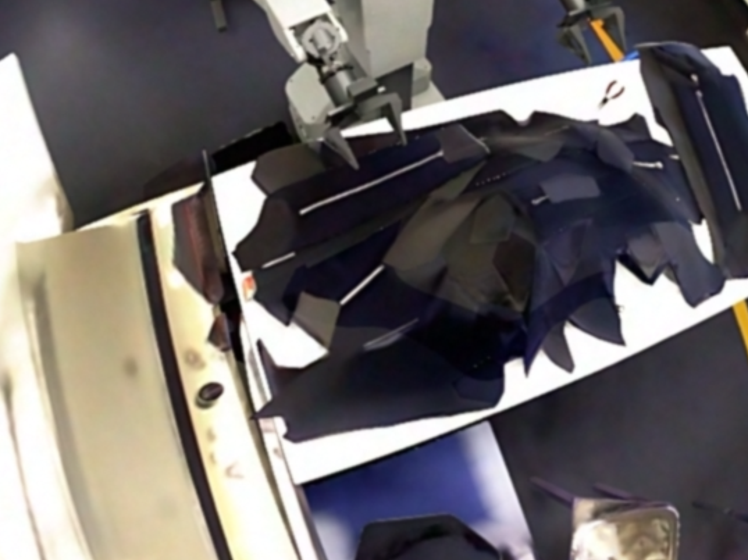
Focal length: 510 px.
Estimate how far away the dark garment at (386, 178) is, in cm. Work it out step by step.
Real size ≈ 49.9 cm
Endpoints: (239, 240), (478, 140)
Size in pixels = sqrt((478 - 239)^2 + (240 - 140)^2) = 259 px
Depth = focal length * real size / size in pixels = 510 * 49.9 / 259 = 98.3 cm
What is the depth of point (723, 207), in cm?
96.1
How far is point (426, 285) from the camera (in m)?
0.86
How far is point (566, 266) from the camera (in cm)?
83.5
